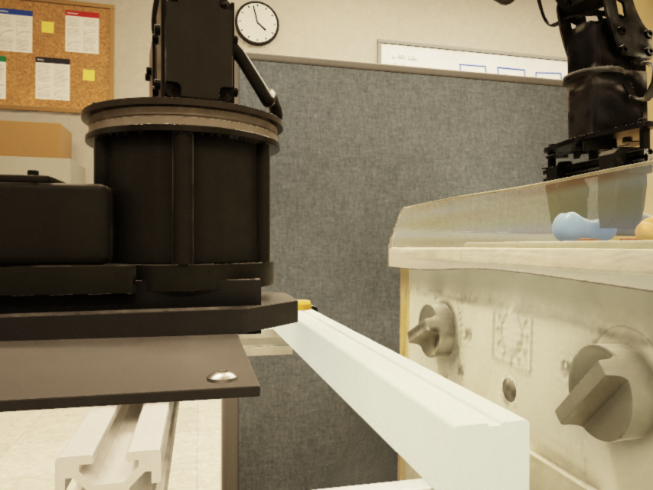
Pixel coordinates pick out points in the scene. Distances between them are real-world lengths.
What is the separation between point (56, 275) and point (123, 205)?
41 millimetres

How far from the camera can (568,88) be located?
15.46 inches

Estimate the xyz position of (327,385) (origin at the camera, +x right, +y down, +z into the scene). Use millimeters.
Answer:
(1, 159, 625)

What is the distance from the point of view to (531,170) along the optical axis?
2.306ft

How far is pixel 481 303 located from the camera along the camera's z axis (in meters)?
0.353

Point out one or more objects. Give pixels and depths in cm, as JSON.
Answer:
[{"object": "stove knob", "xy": [622, 390], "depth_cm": 21.5}]

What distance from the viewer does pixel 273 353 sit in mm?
410

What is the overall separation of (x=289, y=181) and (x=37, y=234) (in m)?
0.413

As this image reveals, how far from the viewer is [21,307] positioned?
0.767 ft

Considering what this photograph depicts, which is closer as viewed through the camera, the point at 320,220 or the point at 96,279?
the point at 96,279

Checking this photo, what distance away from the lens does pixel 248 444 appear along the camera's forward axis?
0.601 meters

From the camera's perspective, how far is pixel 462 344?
377mm

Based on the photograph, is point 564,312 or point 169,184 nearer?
point 169,184

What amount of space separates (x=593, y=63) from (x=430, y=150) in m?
0.307

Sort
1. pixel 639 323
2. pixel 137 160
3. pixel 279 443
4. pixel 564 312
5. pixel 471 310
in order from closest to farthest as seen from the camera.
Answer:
pixel 639 323 → pixel 137 160 → pixel 564 312 → pixel 471 310 → pixel 279 443

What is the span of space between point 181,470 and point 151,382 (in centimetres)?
170.2

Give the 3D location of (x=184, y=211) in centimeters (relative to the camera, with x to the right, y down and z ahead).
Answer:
(-6.2, -1.5, 24.3)

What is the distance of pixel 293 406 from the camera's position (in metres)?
0.615
